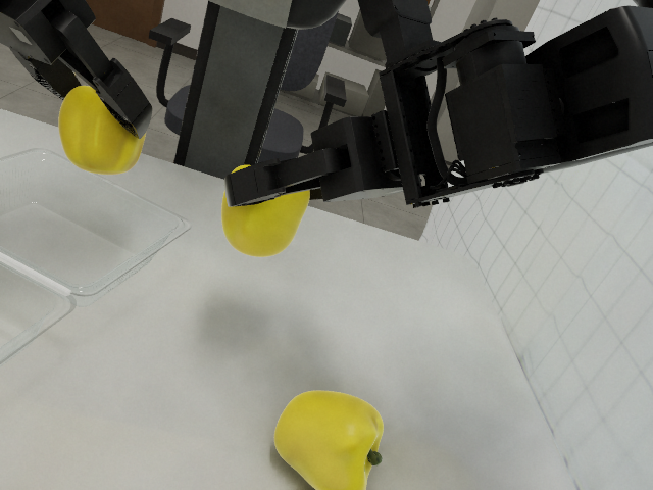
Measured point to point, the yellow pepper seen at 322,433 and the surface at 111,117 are 345 mm apart.
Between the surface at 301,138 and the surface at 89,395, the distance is 1549 mm.
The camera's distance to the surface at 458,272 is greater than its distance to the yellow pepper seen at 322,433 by 446 mm.
